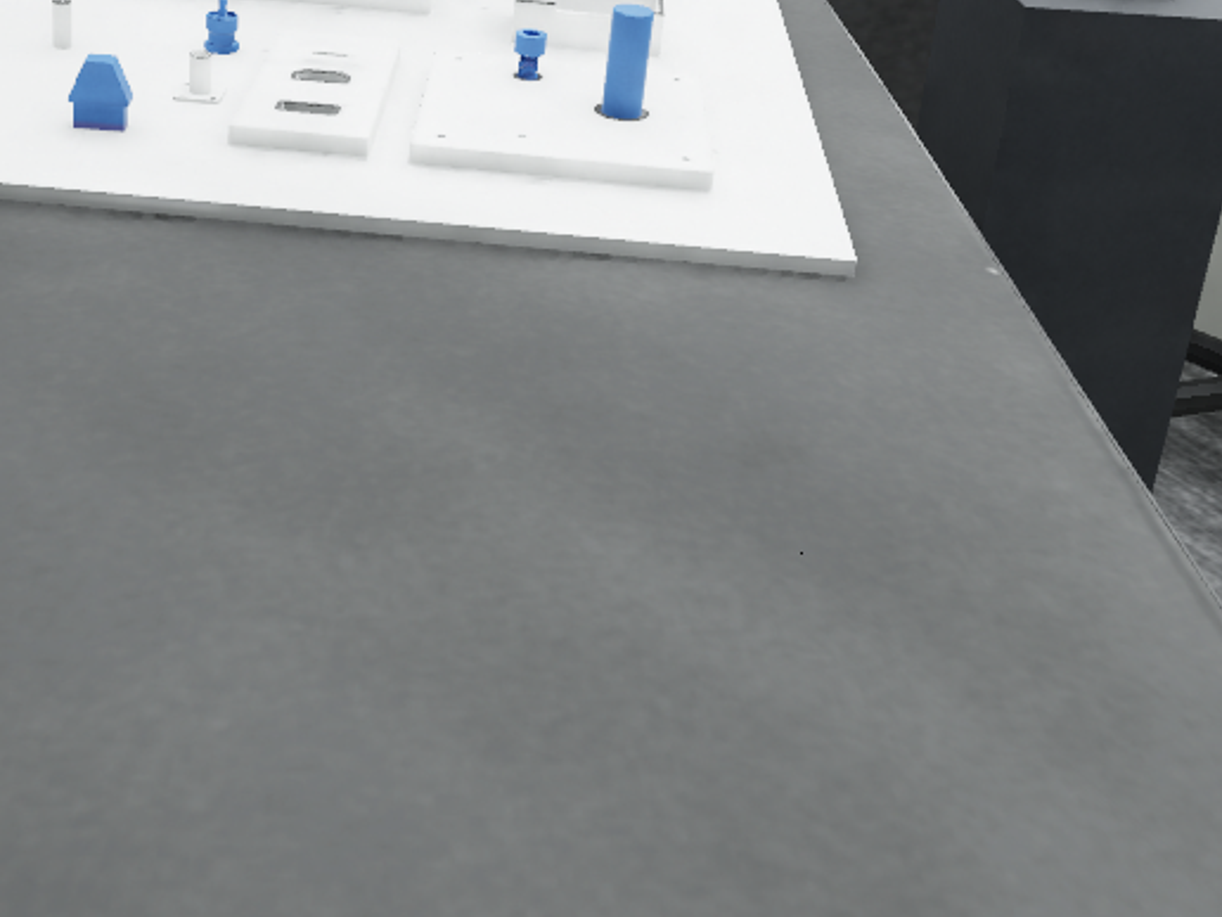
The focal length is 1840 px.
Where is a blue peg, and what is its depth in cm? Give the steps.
Location: (635, 20)
Edges: (621, 118), (634, 5)
Span in the image = √((634 - 621)² + (118 - 5)²) = 114 px
Real span ≈ 4.4 cm
Distance from the camera = focal length · real span / span in the image = 1840 · 4.4 / 114 = 71.0 cm
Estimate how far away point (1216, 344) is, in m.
2.102
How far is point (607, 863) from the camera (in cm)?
35.8
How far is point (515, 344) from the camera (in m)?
0.558
